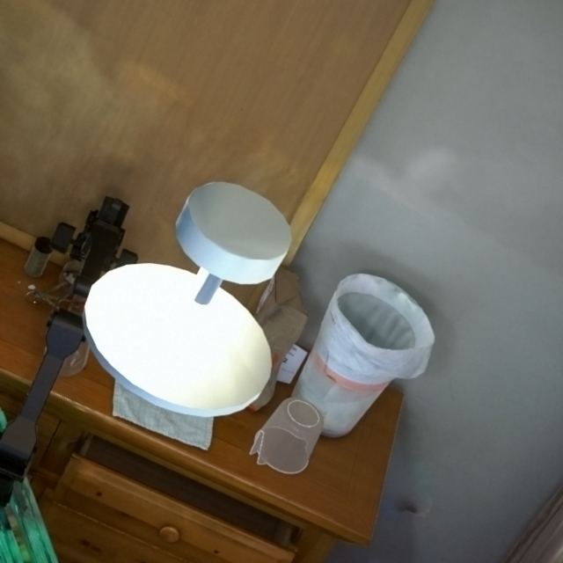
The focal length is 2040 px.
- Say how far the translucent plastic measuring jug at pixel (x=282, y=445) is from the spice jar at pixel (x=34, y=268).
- 0.68 m
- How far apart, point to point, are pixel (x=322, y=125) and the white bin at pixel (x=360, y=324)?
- 0.50 m
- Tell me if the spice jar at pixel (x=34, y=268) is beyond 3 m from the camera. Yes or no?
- yes
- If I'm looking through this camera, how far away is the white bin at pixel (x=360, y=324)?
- 4.54 m
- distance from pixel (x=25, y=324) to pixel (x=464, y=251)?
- 0.98 m
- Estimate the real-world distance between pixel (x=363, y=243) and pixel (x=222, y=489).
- 0.64 m
